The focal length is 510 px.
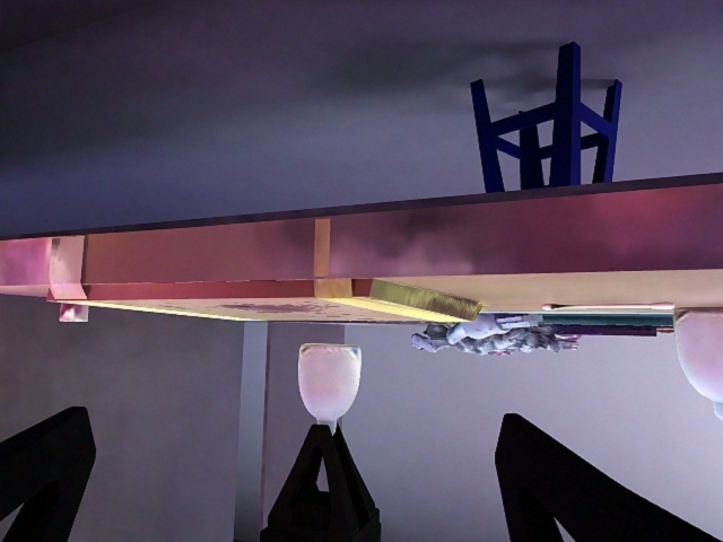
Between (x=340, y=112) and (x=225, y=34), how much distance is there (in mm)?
580

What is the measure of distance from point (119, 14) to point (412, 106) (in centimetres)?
96.9

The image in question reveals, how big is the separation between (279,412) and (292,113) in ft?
3.898

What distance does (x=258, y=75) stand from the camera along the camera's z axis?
5.381ft

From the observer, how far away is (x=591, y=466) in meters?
0.086

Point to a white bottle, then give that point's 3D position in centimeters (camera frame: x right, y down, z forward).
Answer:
[332, 373], at (-2.2, 7.8, 39.0)

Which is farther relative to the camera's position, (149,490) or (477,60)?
(477,60)

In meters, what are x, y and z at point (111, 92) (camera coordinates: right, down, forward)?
(-0.873, -0.625, 1.782)

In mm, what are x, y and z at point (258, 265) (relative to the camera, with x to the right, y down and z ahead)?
(-43, -2, 214)

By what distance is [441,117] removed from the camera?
6.363ft

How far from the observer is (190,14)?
4.354 feet

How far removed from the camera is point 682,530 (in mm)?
68

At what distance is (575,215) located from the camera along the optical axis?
0.539 ft

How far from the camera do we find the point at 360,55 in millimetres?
1512

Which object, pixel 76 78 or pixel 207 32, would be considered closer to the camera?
pixel 207 32

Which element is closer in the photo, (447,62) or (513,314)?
(513,314)

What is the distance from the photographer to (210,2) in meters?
1.279

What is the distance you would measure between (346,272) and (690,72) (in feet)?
5.947
